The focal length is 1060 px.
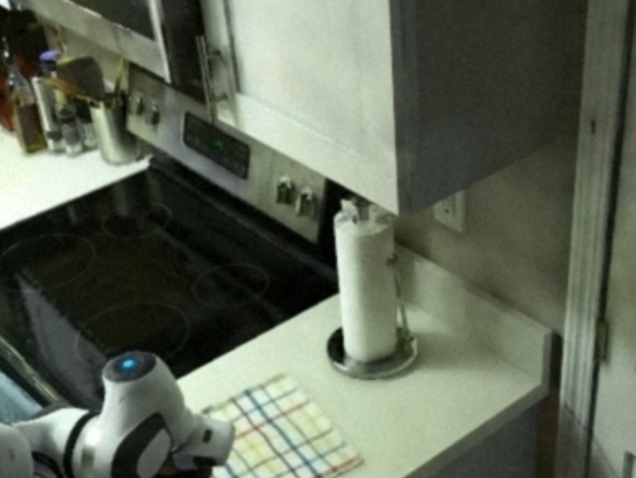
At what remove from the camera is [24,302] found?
7.428 feet

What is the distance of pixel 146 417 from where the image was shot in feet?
4.419

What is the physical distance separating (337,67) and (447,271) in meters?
0.642

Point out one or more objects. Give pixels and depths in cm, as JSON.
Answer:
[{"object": "cooking utensil", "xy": [88, 68], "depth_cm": 266.2}, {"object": "cabinet door", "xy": [268, 5], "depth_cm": 158.2}, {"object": "silver paper towel holder", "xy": [356, 367], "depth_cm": 195.2}]

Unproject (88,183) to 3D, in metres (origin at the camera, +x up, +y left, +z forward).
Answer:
(0.134, 0.562, 2.668)

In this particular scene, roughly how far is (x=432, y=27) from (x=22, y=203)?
58.70 inches

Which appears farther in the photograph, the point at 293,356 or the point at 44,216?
the point at 44,216

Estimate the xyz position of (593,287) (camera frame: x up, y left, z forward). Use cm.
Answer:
(-8.0, -45.5, 173.1)

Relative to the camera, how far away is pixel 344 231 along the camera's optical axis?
1831mm

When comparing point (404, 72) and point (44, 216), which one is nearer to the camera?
point (404, 72)

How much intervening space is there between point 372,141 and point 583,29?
357 millimetres

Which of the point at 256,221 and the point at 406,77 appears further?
the point at 256,221

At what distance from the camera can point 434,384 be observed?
1.920m

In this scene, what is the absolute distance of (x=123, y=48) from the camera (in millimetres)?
1852

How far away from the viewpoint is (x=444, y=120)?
1.489 m

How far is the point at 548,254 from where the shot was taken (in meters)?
1.796

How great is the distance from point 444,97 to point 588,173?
0.309 meters

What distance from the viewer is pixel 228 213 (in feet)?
8.084
